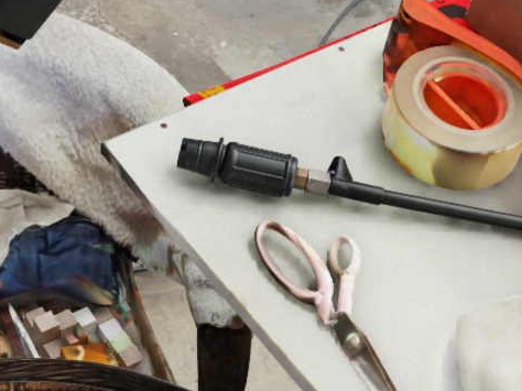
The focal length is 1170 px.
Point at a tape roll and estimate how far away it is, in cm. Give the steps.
Position in the image: (435, 84)
Opposite edges: (402, 167), (485, 39)
Size in the image = √((485 − 402)² + (167 − 39)²) = 153 px
Actual size ≈ 13.9 cm
Depth = focal length × actual size ÷ size in the image = 1170 × 13.9 ÷ 153 = 106.3 cm
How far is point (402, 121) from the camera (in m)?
0.985
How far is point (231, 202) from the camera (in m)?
0.972
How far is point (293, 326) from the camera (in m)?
0.905
